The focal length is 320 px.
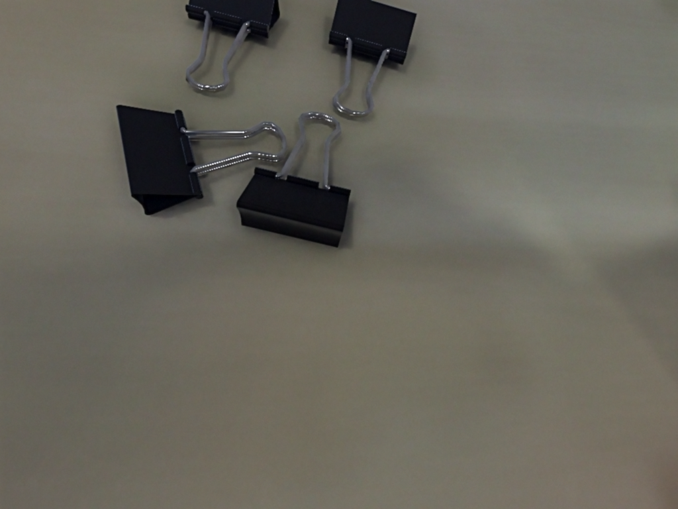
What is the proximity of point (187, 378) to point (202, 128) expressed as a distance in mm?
67

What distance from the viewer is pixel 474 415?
0.248 feet

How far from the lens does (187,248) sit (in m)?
0.080

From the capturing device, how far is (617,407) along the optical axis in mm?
80

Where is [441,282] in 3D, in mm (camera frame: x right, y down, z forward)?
(27, 7, 85)

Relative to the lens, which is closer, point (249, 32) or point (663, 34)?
point (249, 32)

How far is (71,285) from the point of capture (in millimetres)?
74

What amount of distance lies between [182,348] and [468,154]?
9.7cm

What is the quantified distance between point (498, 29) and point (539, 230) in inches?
3.26

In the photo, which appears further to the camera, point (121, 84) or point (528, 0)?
point (528, 0)

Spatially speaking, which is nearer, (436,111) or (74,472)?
(74,472)

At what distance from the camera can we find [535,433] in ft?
0.249

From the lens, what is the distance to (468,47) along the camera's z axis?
116 mm

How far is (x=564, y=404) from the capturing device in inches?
3.10

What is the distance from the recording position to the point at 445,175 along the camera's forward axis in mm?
97

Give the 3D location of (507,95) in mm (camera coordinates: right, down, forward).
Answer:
(58, -55, 111)
